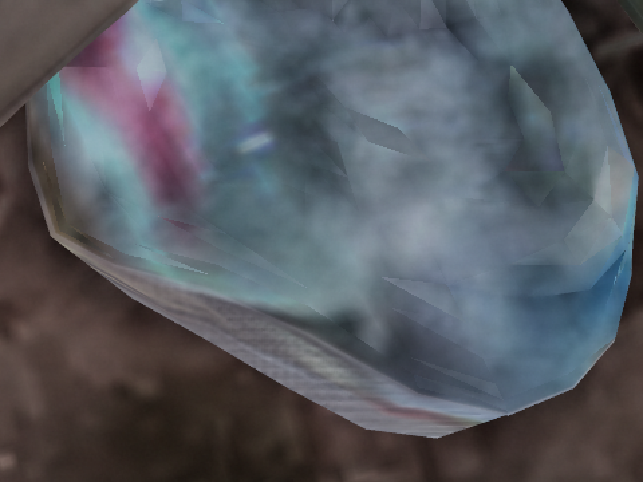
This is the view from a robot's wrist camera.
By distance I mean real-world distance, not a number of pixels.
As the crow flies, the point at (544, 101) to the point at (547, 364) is 3.7 centimetres.
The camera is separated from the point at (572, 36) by 12.4 centimetres.
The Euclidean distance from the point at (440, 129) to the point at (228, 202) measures 2.9 centimetres.
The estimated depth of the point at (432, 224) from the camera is 12.5 centimetres.
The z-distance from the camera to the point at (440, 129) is 12.3 centimetres.
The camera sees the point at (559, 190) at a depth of 11.8 centimetres.
